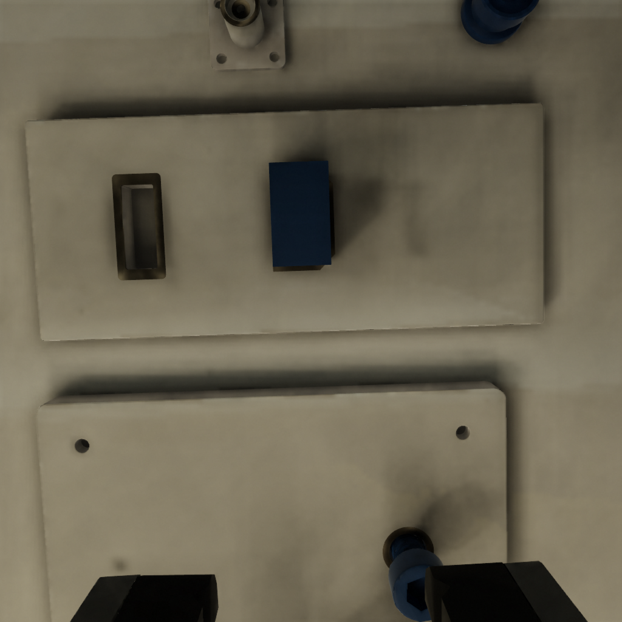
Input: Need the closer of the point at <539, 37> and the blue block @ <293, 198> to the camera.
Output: The blue block @ <293, 198>, I think.
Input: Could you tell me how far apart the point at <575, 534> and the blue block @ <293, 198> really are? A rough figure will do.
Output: About 11 centimeters.
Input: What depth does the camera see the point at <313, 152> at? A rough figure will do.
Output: Looks like 14 centimeters.
